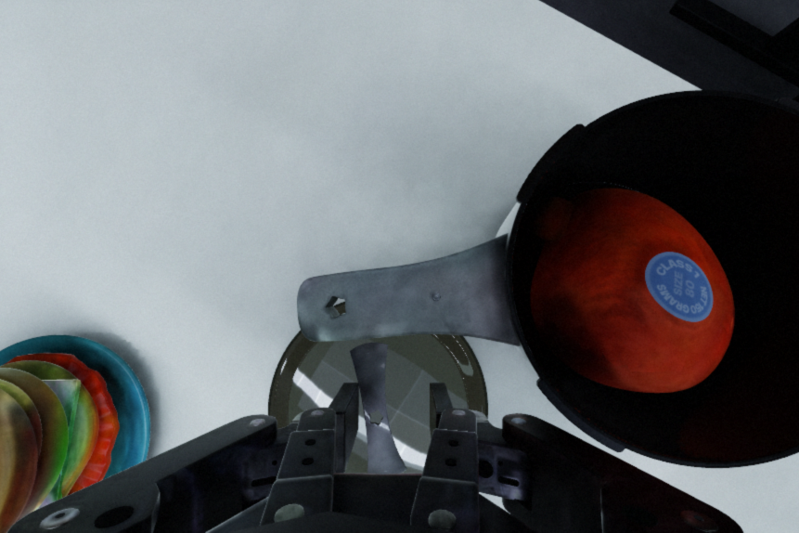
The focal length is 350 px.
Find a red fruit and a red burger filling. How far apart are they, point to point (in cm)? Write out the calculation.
Red fruit: pixel (663, 323), depth ~ 10.3 cm
Red burger filling: pixel (109, 431), depth ~ 15.8 cm
Gap in the image plane ~ 22.0 cm
Depth gap = 15.8 - 10.3 = 5.5 cm
Straight-line distance = sqrt(gap in the image plane**2 + depth gap**2) = sqrt(22.0**2 + 5.5**2) = 22.7 cm
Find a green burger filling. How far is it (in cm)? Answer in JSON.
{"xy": [83, 451], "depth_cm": 15.1}
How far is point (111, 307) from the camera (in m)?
0.185
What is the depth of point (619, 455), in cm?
17.8
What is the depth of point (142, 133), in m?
0.198
